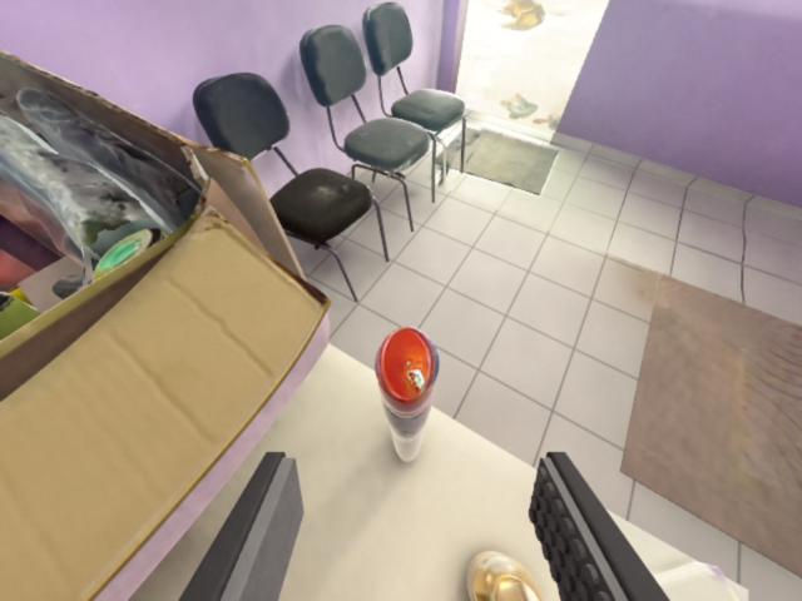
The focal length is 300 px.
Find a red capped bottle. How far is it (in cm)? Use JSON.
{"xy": [404, 391], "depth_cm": 15.3}
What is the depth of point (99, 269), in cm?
18.4
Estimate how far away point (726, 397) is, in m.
1.321
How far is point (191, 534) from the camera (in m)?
0.273
